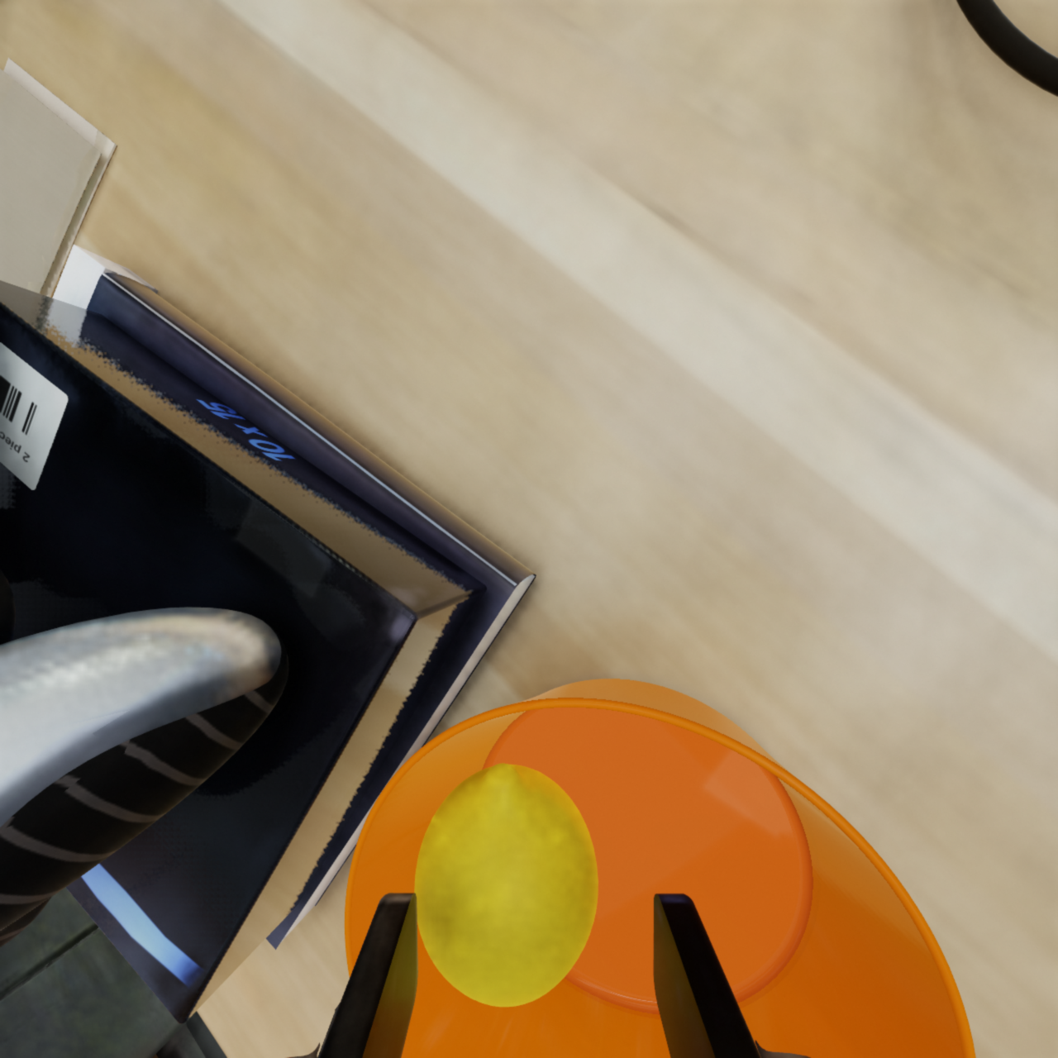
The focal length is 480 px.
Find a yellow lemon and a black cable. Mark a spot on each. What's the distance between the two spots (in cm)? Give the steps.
Yellow lemon: at (517, 821), depth ≈ 10.6 cm
Black cable: at (990, 16), depth ≈ 9.9 cm
Offset in the image plane ≈ 19.9 cm
Depth offset = 10.6 − 9.9 = 0.7 cm
Total distance = √(offset in the image plane² + depth offset²) = √(19.9² + 0.7²) = 19.9 cm
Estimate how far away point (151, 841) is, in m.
0.117
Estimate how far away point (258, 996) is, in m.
0.183
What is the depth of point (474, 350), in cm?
14.9
